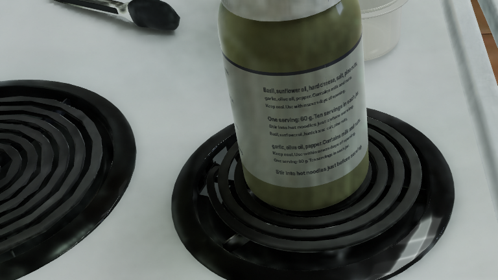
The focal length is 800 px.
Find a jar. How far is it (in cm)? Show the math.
Position in the image: (296, 123)
Opposite edges: (231, 107), (365, 100)
Span in the image = sqrt((365 - 231)^2 + (107 - 100)^2) = 134 px
Real span: about 8.2 cm
Depth = focal length * real span / span in the image = 800 * 8.2 / 134 = 49.0 cm
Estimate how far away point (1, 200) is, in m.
0.559
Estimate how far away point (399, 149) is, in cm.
57.8
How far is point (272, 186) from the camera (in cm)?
50.4
